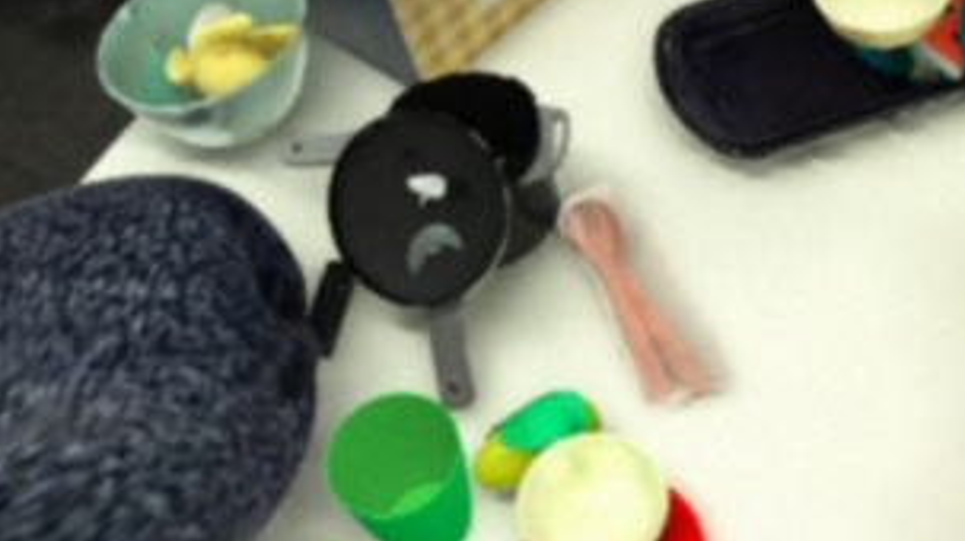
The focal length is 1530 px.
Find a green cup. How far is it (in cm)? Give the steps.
Pixel: (409, 466)
Endpoints: (350, 413), (467, 531)
Size in pixels = √((467 - 350)² + (531 - 413)²) = 166 px
True size ≈ 9.3 cm
Distance from the camera = focal length × true size / size in pixels = 1530 × 9.3 / 166 = 85.7 cm
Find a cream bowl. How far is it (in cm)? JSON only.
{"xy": [864, 1], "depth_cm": 98.1}
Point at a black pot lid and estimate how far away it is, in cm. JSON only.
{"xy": [406, 192], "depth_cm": 95.9}
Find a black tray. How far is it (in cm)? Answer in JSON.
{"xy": [746, 84], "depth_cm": 105.7}
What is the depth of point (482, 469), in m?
0.871
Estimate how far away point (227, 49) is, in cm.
114.1
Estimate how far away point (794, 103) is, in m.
1.032
